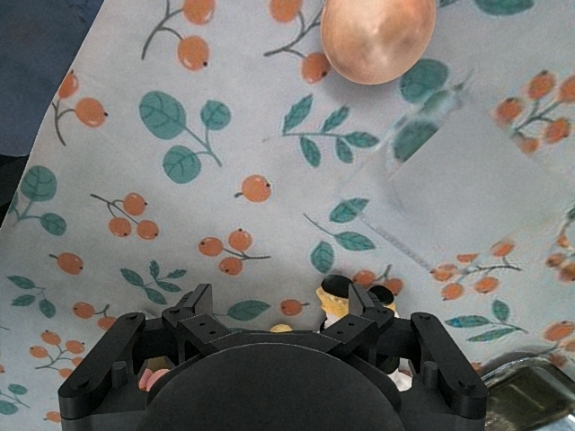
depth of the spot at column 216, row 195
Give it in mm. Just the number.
272
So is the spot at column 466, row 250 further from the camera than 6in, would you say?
Yep
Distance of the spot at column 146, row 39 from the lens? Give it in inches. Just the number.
8.6
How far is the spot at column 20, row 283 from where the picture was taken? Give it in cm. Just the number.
32.0
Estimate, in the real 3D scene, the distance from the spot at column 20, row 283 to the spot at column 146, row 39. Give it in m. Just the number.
0.271
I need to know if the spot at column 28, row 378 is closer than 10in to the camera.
Nope
